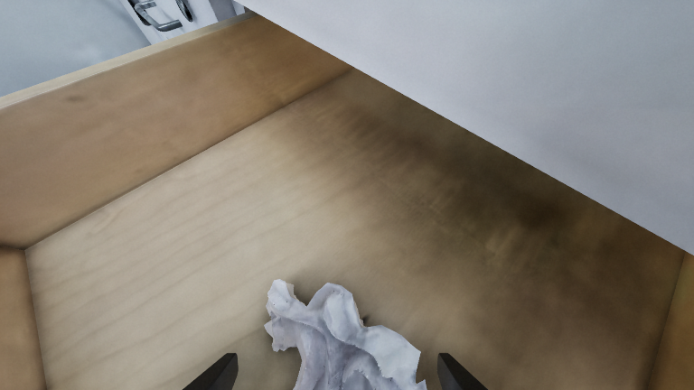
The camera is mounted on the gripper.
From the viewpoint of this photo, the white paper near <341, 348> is 10.2 cm away.
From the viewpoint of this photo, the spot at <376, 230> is 16.4 cm away.
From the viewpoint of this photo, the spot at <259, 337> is 13.0 cm away.
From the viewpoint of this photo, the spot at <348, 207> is 17.5 cm away.
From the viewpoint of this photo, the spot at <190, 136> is 19.1 cm away.
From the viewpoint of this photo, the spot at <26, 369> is 11.8 cm away.
